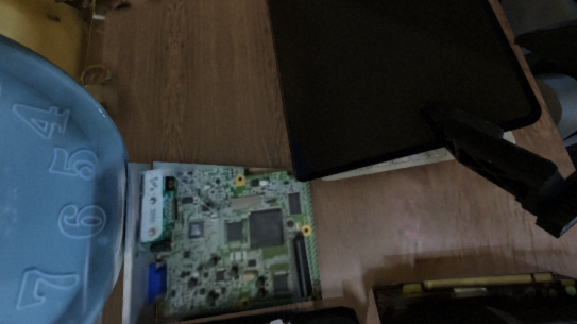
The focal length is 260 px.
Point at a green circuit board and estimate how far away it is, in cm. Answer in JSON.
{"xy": [190, 232], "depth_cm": 23.6}
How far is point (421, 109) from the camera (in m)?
0.17
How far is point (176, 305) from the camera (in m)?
0.22
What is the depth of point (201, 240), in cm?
23.4
